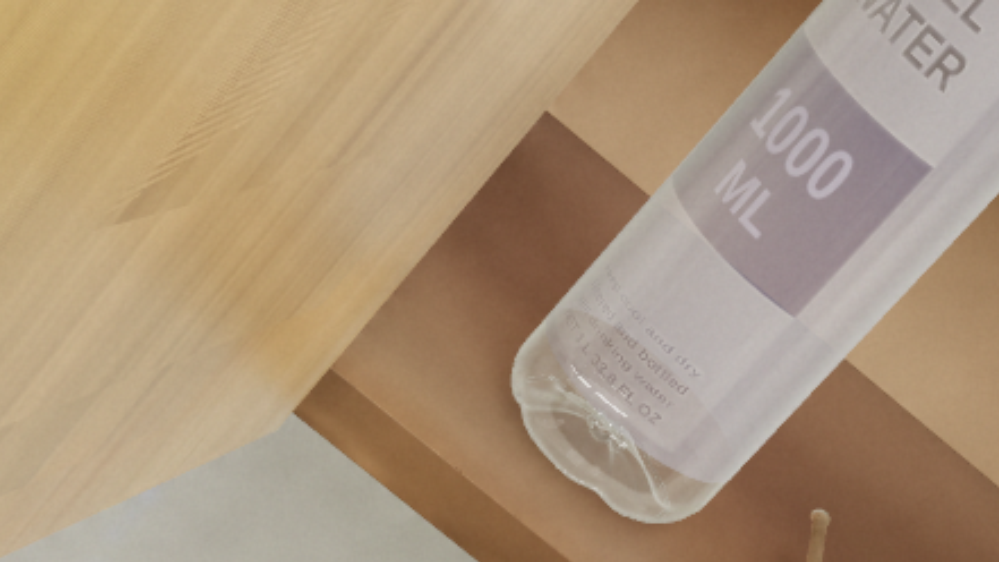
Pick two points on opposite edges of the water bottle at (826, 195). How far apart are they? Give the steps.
Real size ≈ 7.1 cm
Edge pixels: (731, 106), (916, 280)
Size in the image = √((916 − 731)² + (280 − 106)²) = 254 px
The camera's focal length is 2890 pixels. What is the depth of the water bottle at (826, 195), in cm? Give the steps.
Distance from the camera = focal length × real size / size in the image = 2890 × 7.1 / 254 = 80.8 cm
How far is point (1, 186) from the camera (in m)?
0.45
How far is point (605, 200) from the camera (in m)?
1.05
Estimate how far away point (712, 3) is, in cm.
105.2
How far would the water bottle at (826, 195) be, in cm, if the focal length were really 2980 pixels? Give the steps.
Distance from the camera = focal length × real size / size in the image = 2980 × 7.1 / 254 = 83.3 cm
